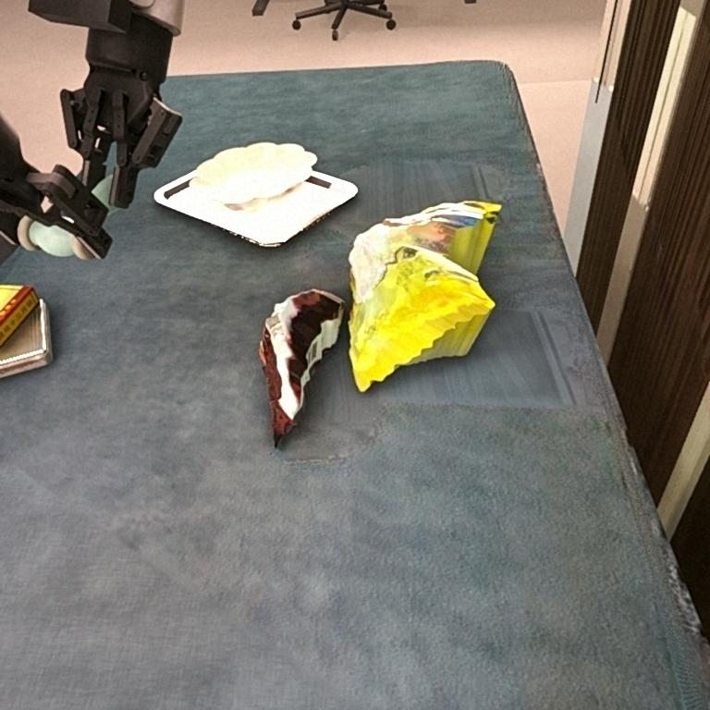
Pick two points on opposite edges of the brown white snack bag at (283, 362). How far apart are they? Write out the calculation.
Actual span ~ 5.9 cm
Edge pixels: (259, 351), (312, 375)
Apparent span = sqrt((312 - 259)**2 + (375 - 351)**2) = 58 px
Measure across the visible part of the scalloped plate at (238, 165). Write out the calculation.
Actual span ~ 18.1 cm
Edge pixels: (190, 185), (315, 160)
Apparent span = sqrt((315 - 190)**2 + (185 - 160)**2) = 127 px
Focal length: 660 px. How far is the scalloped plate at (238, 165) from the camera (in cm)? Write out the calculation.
Distance from the camera = focal length * actual span / apparent span = 660 * 18.1 / 127 = 94.1 cm
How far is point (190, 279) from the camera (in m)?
0.785
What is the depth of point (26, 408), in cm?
63.6
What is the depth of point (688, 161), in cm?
80.8
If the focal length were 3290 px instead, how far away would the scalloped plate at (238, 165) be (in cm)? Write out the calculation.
Distance from the camera = focal length * actual span / apparent span = 3290 * 18.1 / 127 = 468.9 cm
